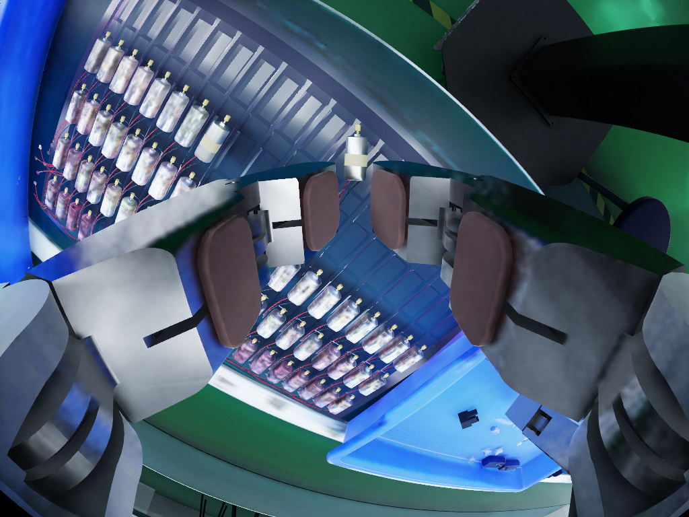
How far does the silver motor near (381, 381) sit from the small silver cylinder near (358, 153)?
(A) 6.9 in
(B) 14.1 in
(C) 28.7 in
(A) 6.9 in
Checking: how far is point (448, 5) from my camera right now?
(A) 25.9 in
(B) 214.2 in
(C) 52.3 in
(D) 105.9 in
(A) 25.9 in
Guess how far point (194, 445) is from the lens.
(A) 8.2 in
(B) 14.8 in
(B) 14.8 in
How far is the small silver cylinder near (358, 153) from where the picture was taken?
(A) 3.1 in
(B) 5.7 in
(B) 5.7 in
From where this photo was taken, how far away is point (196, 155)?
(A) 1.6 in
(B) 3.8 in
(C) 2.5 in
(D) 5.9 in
(D) 5.9 in
